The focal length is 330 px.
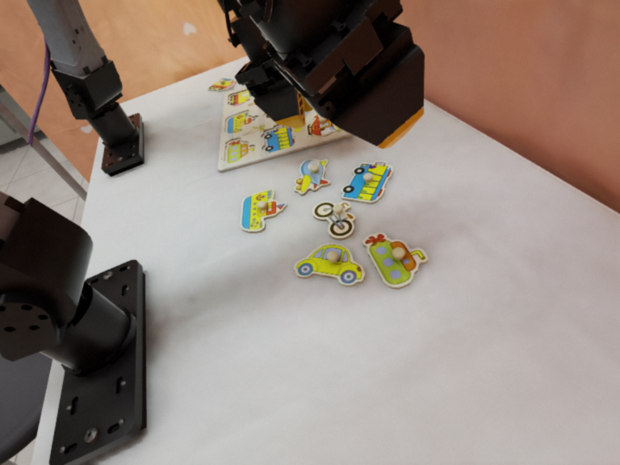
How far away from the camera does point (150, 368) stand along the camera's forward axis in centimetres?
31.6

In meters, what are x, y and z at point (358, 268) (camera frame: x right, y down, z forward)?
(0.049, 0.037, 0.337)

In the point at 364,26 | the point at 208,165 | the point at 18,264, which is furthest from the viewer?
the point at 208,165

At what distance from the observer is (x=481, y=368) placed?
0.254 m

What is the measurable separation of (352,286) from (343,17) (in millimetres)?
229

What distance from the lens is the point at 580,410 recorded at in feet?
0.733

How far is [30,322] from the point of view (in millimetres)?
227

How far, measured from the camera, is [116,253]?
0.443 m

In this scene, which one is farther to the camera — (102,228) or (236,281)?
(102,228)

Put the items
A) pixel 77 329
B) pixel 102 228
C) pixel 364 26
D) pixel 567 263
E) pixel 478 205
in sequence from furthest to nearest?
pixel 102 228 > pixel 478 205 > pixel 567 263 > pixel 77 329 > pixel 364 26

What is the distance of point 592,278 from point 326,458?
26.4cm

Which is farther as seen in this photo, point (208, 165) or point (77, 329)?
point (208, 165)

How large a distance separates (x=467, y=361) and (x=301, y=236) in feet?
0.692

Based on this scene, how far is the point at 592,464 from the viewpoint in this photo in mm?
204

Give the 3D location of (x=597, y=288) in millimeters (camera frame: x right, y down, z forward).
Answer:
(240, 47, 275)

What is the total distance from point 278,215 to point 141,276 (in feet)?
0.581

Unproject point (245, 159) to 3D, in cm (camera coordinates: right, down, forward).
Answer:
(-10.1, -11.5, 51.9)

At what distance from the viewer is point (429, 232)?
352mm

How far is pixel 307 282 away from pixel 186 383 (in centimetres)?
14.5

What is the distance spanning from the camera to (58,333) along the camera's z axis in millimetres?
249

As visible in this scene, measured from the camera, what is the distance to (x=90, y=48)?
0.504 metres

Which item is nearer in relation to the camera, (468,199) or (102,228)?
(468,199)

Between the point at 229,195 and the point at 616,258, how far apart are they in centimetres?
43.4
